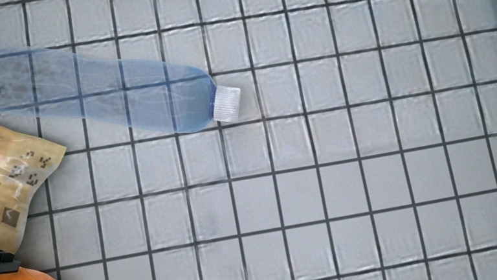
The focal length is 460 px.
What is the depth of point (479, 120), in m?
0.407
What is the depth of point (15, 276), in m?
0.335
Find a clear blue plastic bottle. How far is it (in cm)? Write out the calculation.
Pixel: (136, 91)
Opposite edges: (102, 121), (109, 59)
Size in the image = sqrt((109 - 102)^2 + (121 - 59)^2) = 62 px
True size ≈ 4.9 cm
Depth = focal length * true size / size in the image = 460 * 4.9 / 62 = 36.4 cm
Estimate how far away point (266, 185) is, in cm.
39.5
